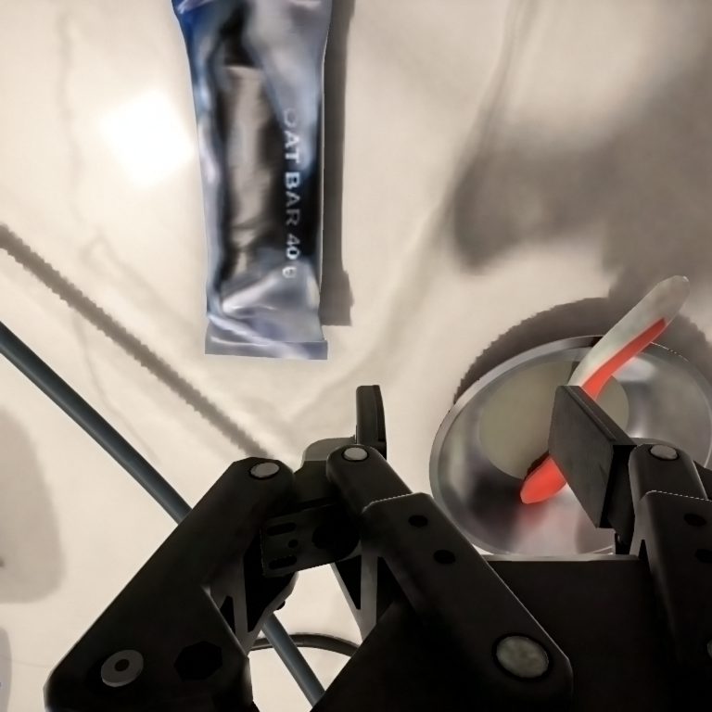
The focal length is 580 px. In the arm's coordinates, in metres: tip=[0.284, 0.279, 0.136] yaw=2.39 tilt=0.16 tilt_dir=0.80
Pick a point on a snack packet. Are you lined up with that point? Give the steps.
Snack packet: pixel (230, 42)
Spot straight below the gripper: (426, 281)
Gap right in the picture ≈ -0.072 m
Gap up in the picture ≈ 0.092 m
Picture right, in the arm's axes = (cos(yaw), sin(yaw)) = (cos(2.39), sin(2.39)) = (-0.731, 0.683)
Picture up, in the arm's axes = (-sin(yaw), cos(yaw)) = (-0.683, -0.731)
Move = gap right · picture right + gap up · picture up = -0.072 · (-0.731, 0.683) + 0.092 · (-0.683, -0.731) = (-0.010, -0.116) m
New position = tip + move = (0.284, 0.279) + (-0.010, -0.116) = (0.274, 0.163) m
Distance to move = √((-0.010)² + (-0.116)²) = 0.116 m
Lined up (within 0.02 m)? 0.116 ≥ 0.02, so no
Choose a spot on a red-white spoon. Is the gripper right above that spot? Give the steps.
Red-white spoon: pixel (625, 338)
Spot straight below the gripper: (426, 281)
Gap right in the picture ≈ 0.062 m
Gap up in the picture ≈ 0.002 m
Picture right, in the arm's axes = (cos(yaw), sin(yaw)) = (cos(2.39), sin(2.39)) = (-0.731, 0.683)
Picture up, in the arm's axes = (-sin(yaw), cos(yaw)) = (-0.683, -0.731)
Move = gap right · picture right + gap up · picture up = 0.062 · (-0.731, 0.683) + 0.002 · (-0.683, -0.731) = (-0.047, 0.041) m
New position = tip + move = (0.284, 0.279) + (-0.047, 0.041) = (0.237, 0.320) m
Distance to move = √((-0.047)² + 0.041²) = 0.062 m
Lined up (within 0.02 m)? 0.062 ≥ 0.02, so no
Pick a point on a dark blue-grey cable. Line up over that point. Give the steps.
Dark blue-grey cable: pixel (172, 499)
Spot straight below the gripper: (426, 281)
Gap right in the picture ≈ -0.109 m
Gap up in the picture ≈ -0.080 m
Picture right, in the arm's axes = (cos(yaw), sin(yaw)) = (cos(2.39), sin(2.39)) = (-0.731, 0.683)
Picture up, in the arm's axes = (-sin(yaw), cos(yaw)) = (-0.683, -0.731)
Move = gap right · picture right + gap up · picture up = -0.109 · (-0.731, 0.683) + (-0.080) · (-0.683, -0.731) = (0.134, -0.016) m
New position = tip + move = (0.284, 0.279) + (0.134, -0.016) = (0.418, 0.263) m
Distance to move = √(0.134² + (-0.016)²) = 0.135 m
Lined up to begin with (within 0.02 m)? 0.135 ≥ 0.02, so no
